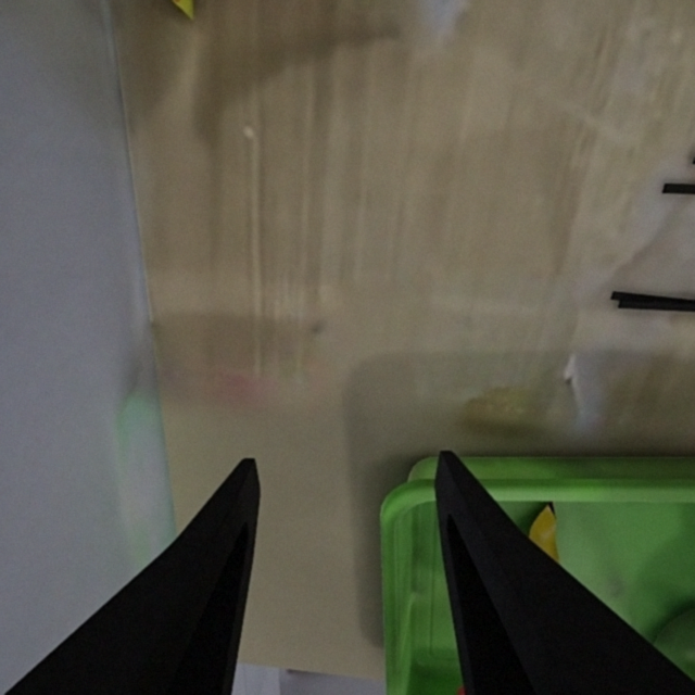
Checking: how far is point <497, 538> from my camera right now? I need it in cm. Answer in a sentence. Point <497, 538> is at a depth of 7.6 cm.
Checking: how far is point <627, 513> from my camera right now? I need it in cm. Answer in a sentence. Point <627, 513> is at a depth of 28.8 cm.
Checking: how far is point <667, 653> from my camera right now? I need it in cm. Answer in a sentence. Point <667, 653> is at a depth of 31.3 cm.
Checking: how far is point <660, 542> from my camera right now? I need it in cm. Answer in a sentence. Point <660, 542> is at a depth of 29.6 cm.
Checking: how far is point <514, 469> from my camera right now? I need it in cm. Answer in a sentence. Point <514, 469> is at a depth of 25.7 cm.
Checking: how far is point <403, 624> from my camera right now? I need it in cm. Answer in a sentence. Point <403, 624> is at a depth of 29.7 cm.
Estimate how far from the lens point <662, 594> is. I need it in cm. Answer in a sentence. Seen from the camera, point <662, 594> lies at a depth of 31.7 cm.
